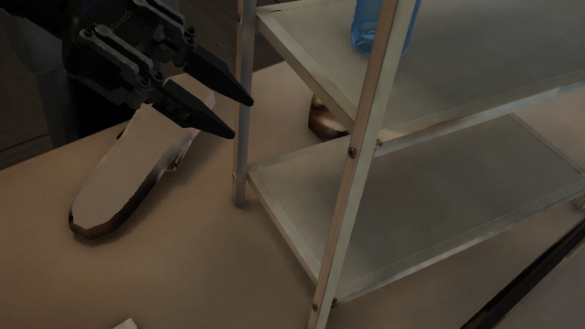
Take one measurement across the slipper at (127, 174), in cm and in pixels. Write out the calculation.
True size ~ 9.0 cm
Endpoints: (103, 157), (150, 191)
Size in pixels = sqrt((150 - 103)**2 + (191 - 157)**2) = 58 px
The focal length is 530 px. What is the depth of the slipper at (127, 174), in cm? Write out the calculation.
Depth = focal length * true size / size in pixels = 530 * 9.0 / 58 = 82.2 cm
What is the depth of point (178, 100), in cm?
36.3
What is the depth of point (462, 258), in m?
0.791
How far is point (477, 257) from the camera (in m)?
0.795
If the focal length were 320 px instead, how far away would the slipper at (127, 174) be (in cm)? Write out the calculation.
Depth = focal length * true size / size in pixels = 320 * 9.0 / 58 = 49.7 cm
